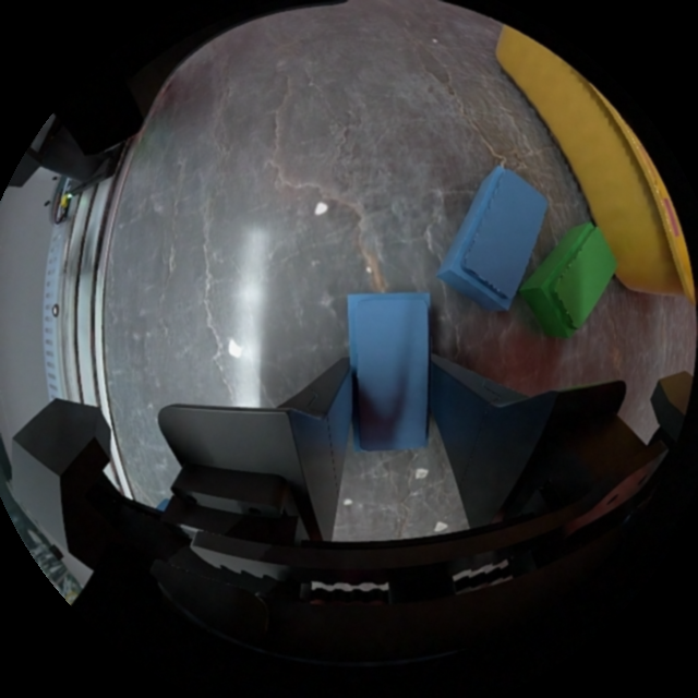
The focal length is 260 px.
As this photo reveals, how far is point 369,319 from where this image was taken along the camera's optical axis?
92mm

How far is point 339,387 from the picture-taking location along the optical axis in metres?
0.077

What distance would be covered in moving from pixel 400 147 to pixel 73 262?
250 millimetres

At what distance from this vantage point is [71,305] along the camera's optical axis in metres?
0.120

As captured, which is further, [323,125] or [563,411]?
[323,125]

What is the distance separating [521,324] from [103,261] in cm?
26.4

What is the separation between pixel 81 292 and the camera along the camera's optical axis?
0.389 feet

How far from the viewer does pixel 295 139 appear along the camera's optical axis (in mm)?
106

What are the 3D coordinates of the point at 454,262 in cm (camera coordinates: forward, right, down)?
(9.4, 4.2, -3.4)

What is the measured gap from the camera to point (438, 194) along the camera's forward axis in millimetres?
108

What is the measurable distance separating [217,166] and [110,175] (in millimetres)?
108

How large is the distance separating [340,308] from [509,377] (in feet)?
0.307

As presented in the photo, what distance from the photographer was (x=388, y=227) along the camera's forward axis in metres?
0.111

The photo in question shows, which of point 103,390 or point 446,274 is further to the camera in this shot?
point 103,390

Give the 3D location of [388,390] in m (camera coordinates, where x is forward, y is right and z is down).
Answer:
(0.094, 0.015, 0.015)

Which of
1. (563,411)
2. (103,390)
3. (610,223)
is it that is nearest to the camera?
(563,411)

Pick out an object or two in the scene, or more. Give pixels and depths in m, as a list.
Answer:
- blue long toy brick (402,321): 0.091 m
- green long toy brick (586,245): 0.085 m

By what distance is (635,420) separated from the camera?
11.9 cm
